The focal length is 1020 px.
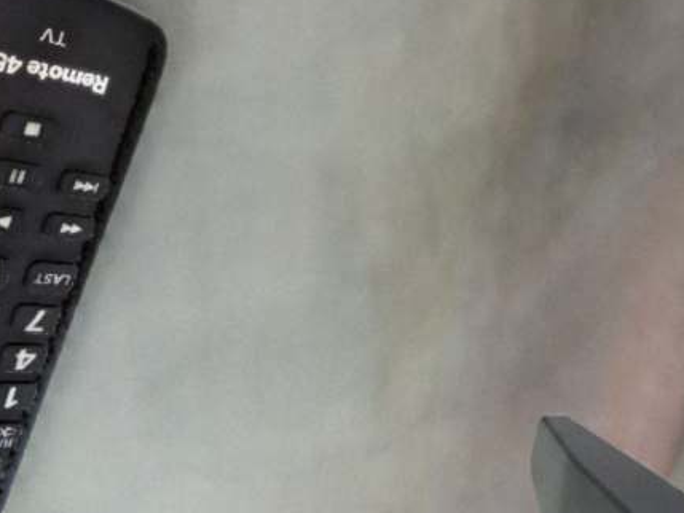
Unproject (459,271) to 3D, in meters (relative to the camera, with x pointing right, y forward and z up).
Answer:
(0.036, 0.318, -0.005)

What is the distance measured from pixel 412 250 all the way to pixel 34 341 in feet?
0.41

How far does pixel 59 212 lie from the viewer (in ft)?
0.66

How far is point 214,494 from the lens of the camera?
315 millimetres

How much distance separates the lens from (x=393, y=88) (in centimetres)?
26.3

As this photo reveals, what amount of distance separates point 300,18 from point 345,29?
13 millimetres

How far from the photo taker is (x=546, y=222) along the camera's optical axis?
0.33 m

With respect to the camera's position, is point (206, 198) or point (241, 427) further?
point (241, 427)

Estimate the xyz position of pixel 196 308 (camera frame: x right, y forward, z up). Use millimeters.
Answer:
(-39, 269, -14)

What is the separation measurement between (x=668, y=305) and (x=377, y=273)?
0.15 meters

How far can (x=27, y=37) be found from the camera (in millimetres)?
179

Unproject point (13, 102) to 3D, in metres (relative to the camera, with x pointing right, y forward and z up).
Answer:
(-0.060, 0.184, 0.028)

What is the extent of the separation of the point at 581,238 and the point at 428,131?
8.8cm

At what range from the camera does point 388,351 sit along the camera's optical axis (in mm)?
321

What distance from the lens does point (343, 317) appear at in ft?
0.99

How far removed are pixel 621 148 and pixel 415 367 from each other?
3.70 inches

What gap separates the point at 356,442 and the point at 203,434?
6.2 cm

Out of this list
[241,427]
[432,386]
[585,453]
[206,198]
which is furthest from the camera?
[432,386]

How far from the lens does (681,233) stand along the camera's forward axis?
370 millimetres

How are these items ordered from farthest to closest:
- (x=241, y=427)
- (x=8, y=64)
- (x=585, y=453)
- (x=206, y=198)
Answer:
(x=241, y=427)
(x=206, y=198)
(x=8, y=64)
(x=585, y=453)

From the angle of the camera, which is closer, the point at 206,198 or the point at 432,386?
the point at 206,198

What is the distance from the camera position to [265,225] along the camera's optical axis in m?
0.27
